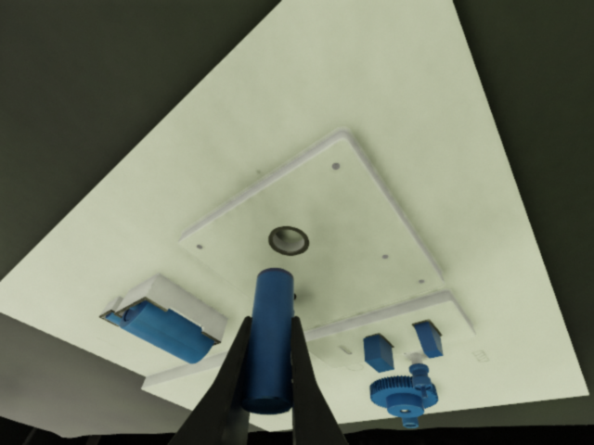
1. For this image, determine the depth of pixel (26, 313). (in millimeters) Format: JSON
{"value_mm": 252}
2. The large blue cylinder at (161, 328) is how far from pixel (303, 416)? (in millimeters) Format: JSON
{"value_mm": 146}
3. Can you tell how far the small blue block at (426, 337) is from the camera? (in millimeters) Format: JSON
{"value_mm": 185}
